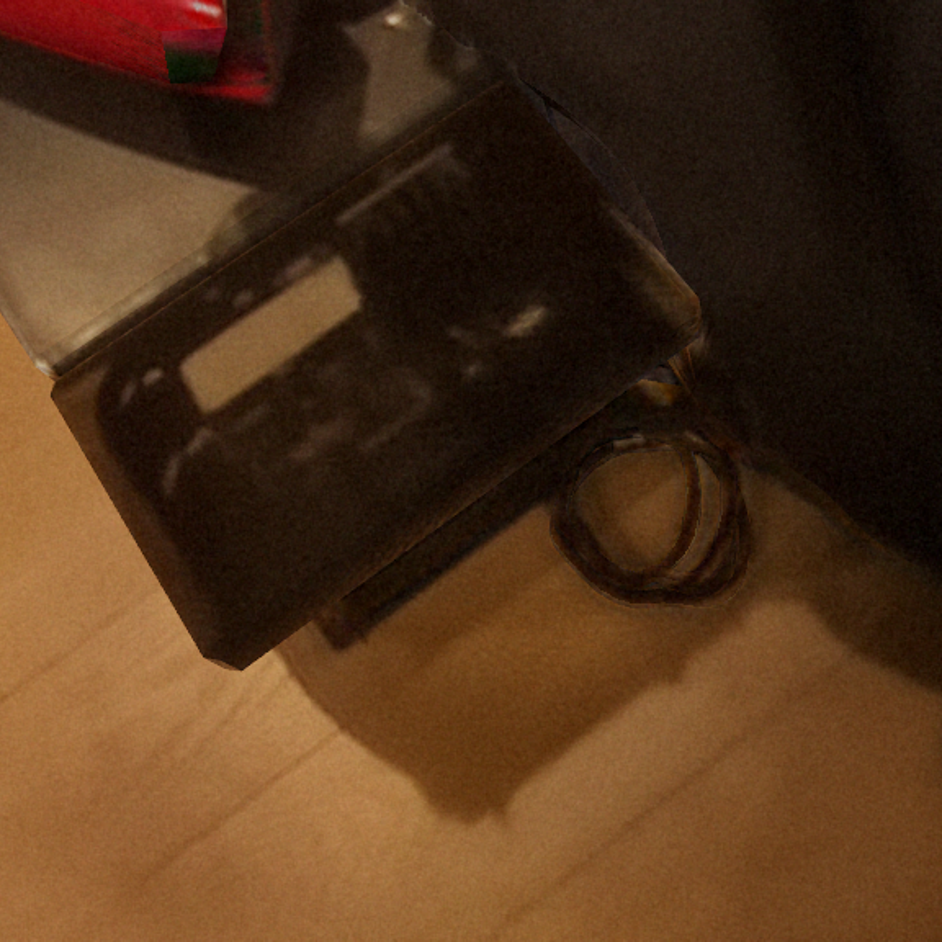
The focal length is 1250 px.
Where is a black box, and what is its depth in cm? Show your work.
Position in the image: (262, 481)
Endpoints: (132, 537), (608, 191)
Size in the image = sqrt((608 - 132)^2 + (537 - 191)^2) = 588 px
True size: about 14.7 cm
Depth = focal length * true size / size in the image = 1250 * 14.7 / 588 = 31.2 cm
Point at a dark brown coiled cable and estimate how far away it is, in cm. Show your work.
Position in the image: (633, 587)
Endpoints: (551, 515), (750, 520)
Size in the image = sqrt((750 - 551)^2 + (520 - 515)^2) = 199 px
True size: about 8.7 cm
Depth = focal length * true size / size in the image = 1250 * 8.7 / 199 = 54.6 cm
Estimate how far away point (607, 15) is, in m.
0.306
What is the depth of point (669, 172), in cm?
36.1
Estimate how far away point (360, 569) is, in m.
0.302
